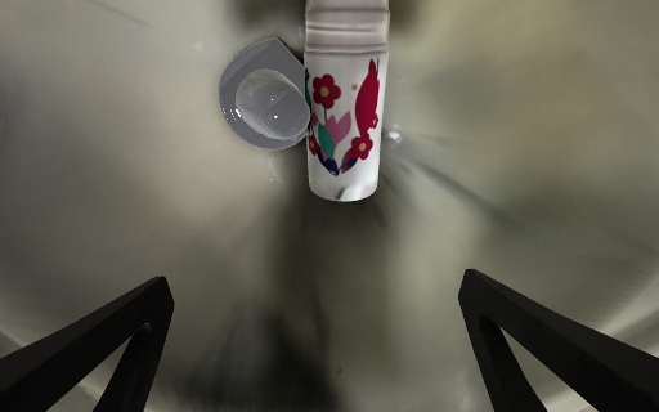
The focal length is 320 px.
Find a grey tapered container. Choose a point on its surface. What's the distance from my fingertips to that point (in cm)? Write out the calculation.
Where the fingertips would meet: pixel (317, 286), depth: about 11.0 cm
Grey tapered container: pixel (249, 99), depth: about 27.0 cm
Ahead = object depth - fingertip depth = 27.0 - 11.0 = 16.0 cm
Right of the fingertips: about -6.4 cm
Down from the fingertips: about -11.7 cm
Straight-line distance = sqrt(ahead^2 + right^2 + down^2) = sqrt(16.0^2 + (-6.4)^2 + (-11.7)^2) = 20.8 cm
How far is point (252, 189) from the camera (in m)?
0.346
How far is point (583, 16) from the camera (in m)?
0.231
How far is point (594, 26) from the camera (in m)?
0.230
